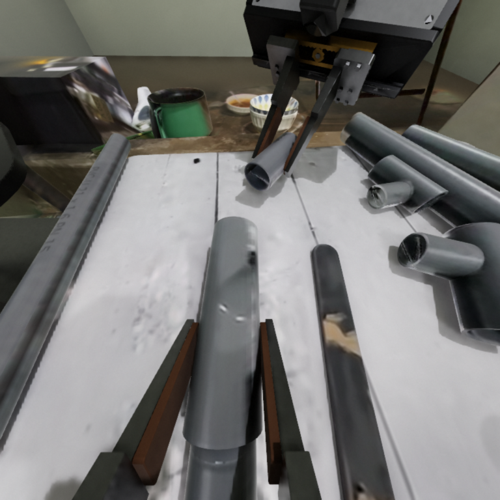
- In the camera on the hand, the short grey pipe segment near 276,159 is how much up or down from the gripper center line (millimetres)? Reply in plain English.
- The up/down offset of the short grey pipe segment near 276,159 from the tool axis, in the gripper frame, is 100 millimeters up.
- How far to go forward till I'm level with the short grey pipe segment near 276,159 (millimetres)? Reply in plain English.
- Ignoring sideways offset, the short grey pipe segment near 276,159 is ahead of the fingertips along the gripper's axis by 90 millimeters.
- How far is the grey pipe fitting near 392,198 from where the picture was taken (millimetres)? Reply in plain English.
- The distance between the lens and the grey pipe fitting near 392,198 is 142 millimeters.
